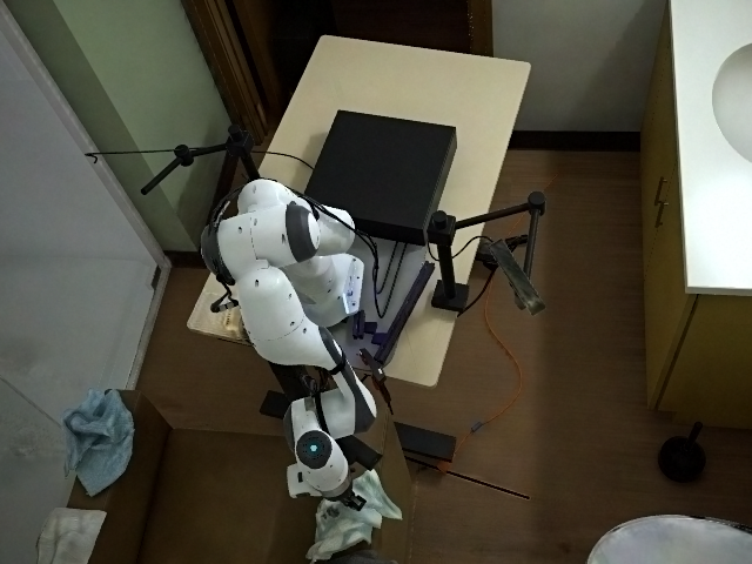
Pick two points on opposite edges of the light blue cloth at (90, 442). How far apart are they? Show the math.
Real span: about 16.9 cm
Edges: (67, 444), (132, 439)
Apparent span = sqrt((132 - 67)^2 + (444 - 439)^2) = 65 px
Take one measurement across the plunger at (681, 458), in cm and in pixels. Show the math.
Real span: about 14.0 cm
Edges: (679, 436), (684, 482)
Apparent span = sqrt((684 - 679)^2 + (482 - 436)^2) = 46 px
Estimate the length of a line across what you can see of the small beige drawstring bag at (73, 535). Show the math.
Real span: about 13.6 cm
Edges: (39, 535), (97, 535)
Apparent span = 97 - 39 = 58 px
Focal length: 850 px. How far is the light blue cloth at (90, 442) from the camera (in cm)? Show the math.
Distance = focal length * real span / apparent span = 850 * 16.9 / 65 = 221.0 cm
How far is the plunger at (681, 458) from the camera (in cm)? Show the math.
Distance = focal length * real span / apparent span = 850 * 14.0 / 46 = 258.7 cm
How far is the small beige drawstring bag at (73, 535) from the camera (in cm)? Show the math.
Distance = focal length * real span / apparent span = 850 * 13.6 / 58 = 199.3 cm
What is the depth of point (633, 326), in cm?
288.1
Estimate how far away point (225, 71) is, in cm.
317.6
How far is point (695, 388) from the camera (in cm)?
244.7
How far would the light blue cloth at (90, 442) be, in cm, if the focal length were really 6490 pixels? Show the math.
Distance = focal length * real span / apparent span = 6490 * 16.9 / 65 = 1687.4 cm
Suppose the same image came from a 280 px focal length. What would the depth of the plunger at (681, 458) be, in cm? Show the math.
Distance = focal length * real span / apparent span = 280 * 14.0 / 46 = 85.2 cm
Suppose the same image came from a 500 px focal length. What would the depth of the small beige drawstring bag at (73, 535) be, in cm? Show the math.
Distance = focal length * real span / apparent span = 500 * 13.6 / 58 = 117.2 cm
